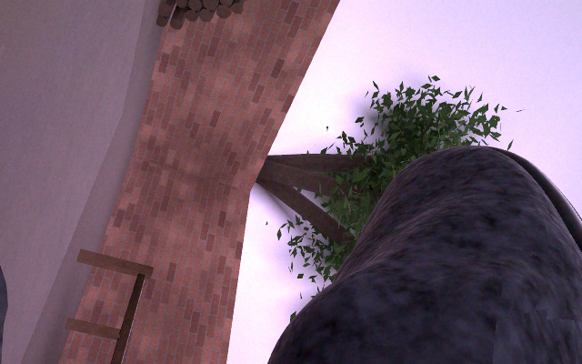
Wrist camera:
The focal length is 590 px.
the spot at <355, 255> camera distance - 23.3 cm
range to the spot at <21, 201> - 171.0 cm
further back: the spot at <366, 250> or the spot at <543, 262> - the spot at <366, 250>
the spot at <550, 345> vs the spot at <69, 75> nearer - the spot at <550, 345>
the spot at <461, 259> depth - 18.4 cm
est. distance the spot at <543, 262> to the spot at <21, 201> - 175.1 cm
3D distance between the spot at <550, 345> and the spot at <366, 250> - 7.7 cm
